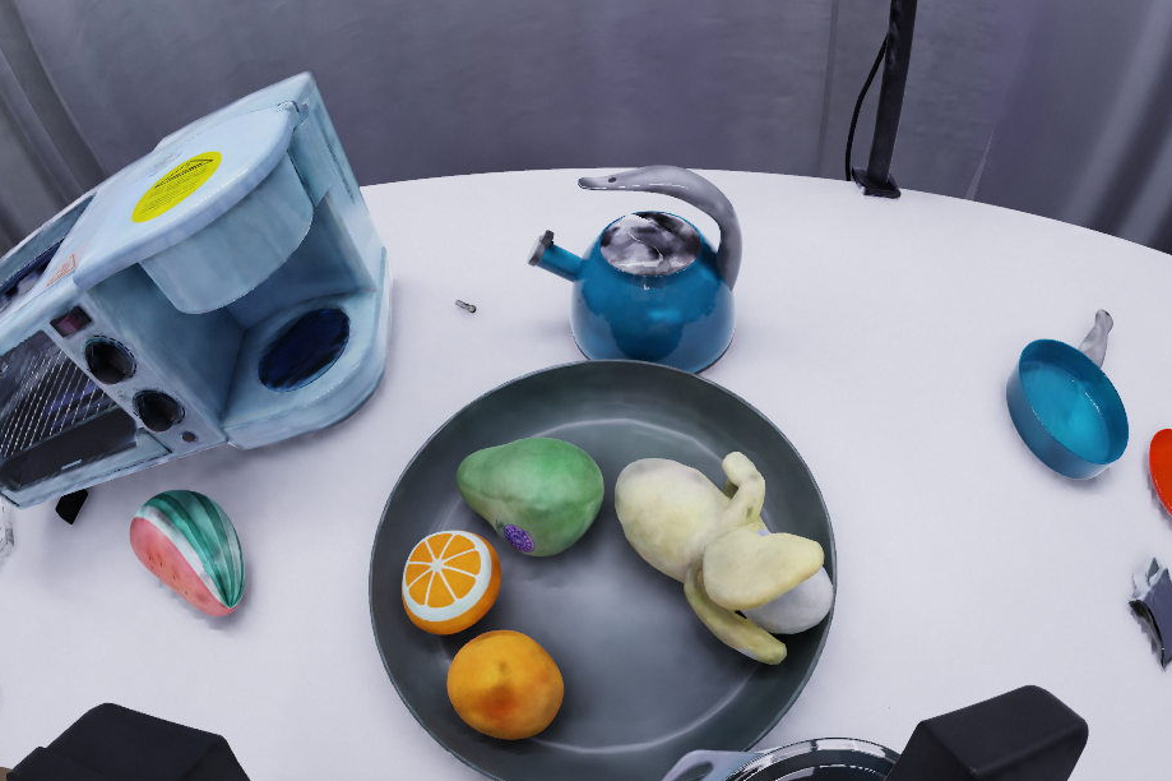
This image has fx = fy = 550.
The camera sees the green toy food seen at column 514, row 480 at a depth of 10.7 inches.
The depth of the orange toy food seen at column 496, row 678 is 8.9 inches.
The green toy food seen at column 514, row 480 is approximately 2.6 inches in width.
